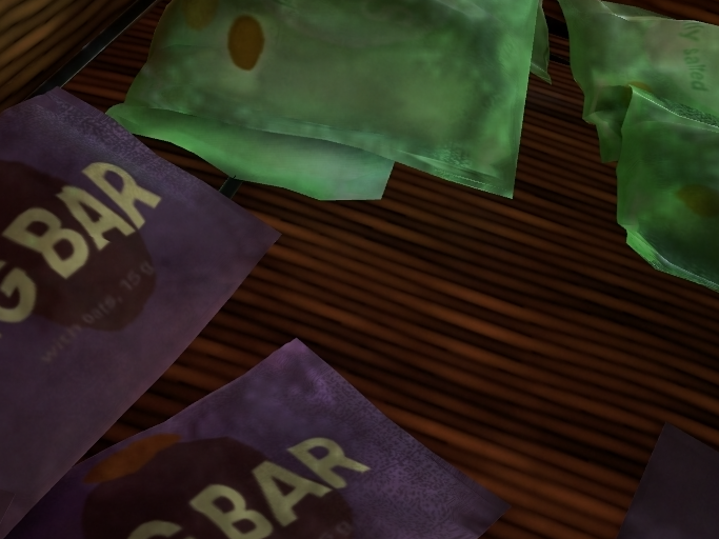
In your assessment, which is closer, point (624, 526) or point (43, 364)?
point (43, 364)

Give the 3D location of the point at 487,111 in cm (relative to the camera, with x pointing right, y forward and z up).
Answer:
(2.5, 19.3, 3.1)

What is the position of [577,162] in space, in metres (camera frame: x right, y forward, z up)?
(0.051, 0.230, 0.025)

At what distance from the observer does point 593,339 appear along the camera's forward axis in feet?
0.61

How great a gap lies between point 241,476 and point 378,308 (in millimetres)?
51

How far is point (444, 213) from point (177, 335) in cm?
7.6

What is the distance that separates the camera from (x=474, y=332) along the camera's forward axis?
180mm

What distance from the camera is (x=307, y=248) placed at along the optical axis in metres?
0.19

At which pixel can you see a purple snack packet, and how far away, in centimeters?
(80, 285), 14.0 centimeters

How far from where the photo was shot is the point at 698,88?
0.22 metres

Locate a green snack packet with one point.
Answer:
(466, 44)

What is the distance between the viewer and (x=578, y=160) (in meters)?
0.23

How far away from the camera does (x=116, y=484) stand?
0.437 feet

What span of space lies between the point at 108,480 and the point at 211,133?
0.09 m

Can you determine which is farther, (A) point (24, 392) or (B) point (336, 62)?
(B) point (336, 62)

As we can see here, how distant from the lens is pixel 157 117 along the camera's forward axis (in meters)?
0.21

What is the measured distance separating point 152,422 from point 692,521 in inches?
3.42

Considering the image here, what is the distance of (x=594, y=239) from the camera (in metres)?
0.21

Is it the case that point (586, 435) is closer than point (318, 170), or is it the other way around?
point (586, 435)
